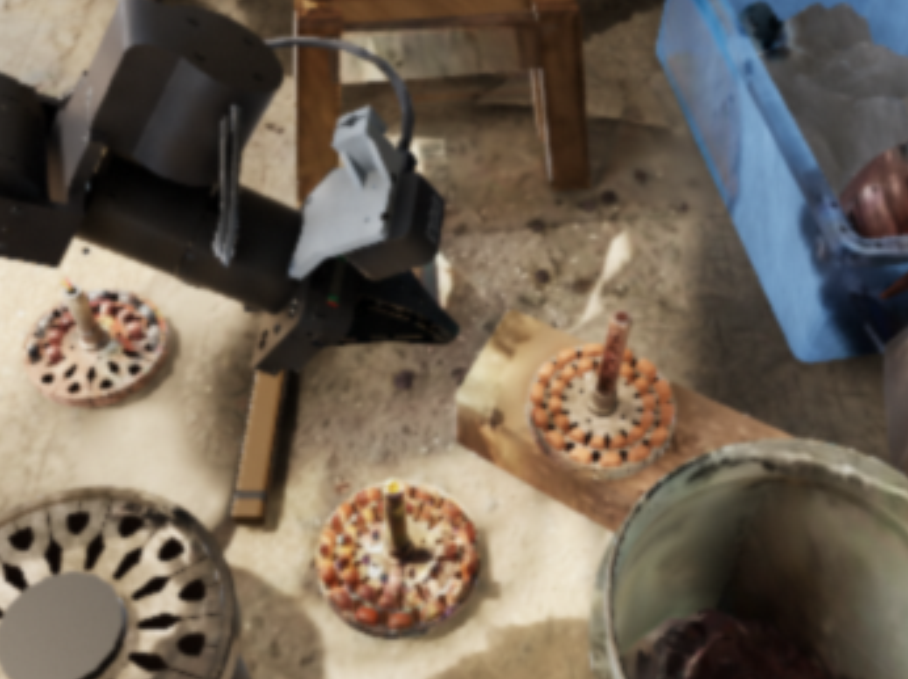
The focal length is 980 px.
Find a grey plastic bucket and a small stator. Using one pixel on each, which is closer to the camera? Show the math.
Grey plastic bucket: pixel (759, 554), depth ≈ 70.3 cm
Small stator: pixel (381, 559), depth ≈ 78.9 cm
Compare the depths: 70.3 < 78.9
Answer: grey plastic bucket
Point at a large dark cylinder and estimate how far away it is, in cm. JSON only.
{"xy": [38, 654], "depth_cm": 47.3}
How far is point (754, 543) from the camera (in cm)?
69.5
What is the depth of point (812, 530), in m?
0.669
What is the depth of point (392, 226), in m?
0.453
